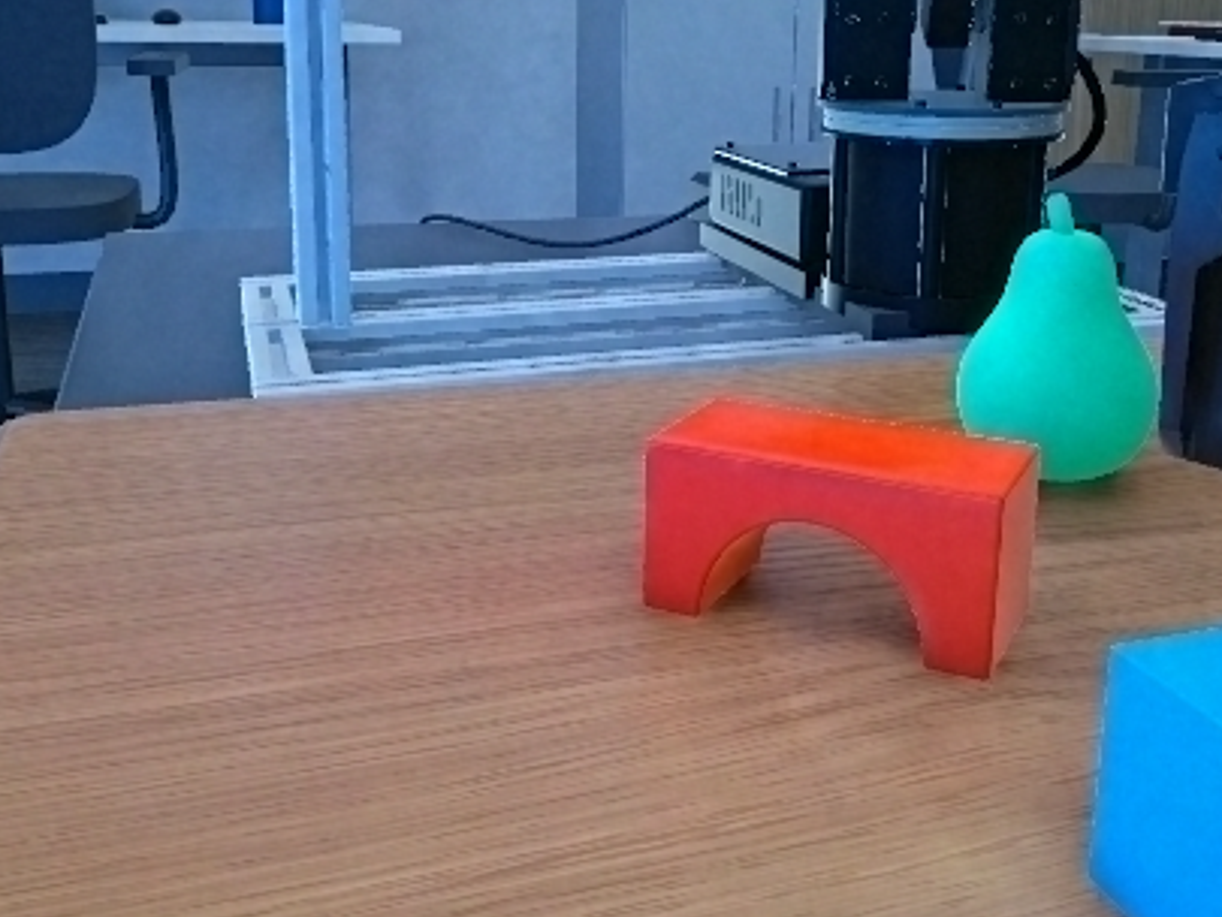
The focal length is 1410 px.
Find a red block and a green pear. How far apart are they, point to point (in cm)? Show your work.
Red block: at (927, 511), depth: about 20.9 cm
Green pear: at (1099, 405), depth: about 28.5 cm
Offset in the image plane: about 5.1 cm
Depth offset = 28.5 - 20.9 = 7.6 cm
Total distance = sqrt(offset in the image plane^2 + depth offset^2) = sqrt(5.1^2 + 7.6^2) = 9.2 cm
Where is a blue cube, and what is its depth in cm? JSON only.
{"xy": [1211, 824], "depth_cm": 14.2}
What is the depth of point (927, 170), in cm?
52.5
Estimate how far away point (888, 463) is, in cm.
21.8
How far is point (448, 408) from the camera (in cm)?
34.8
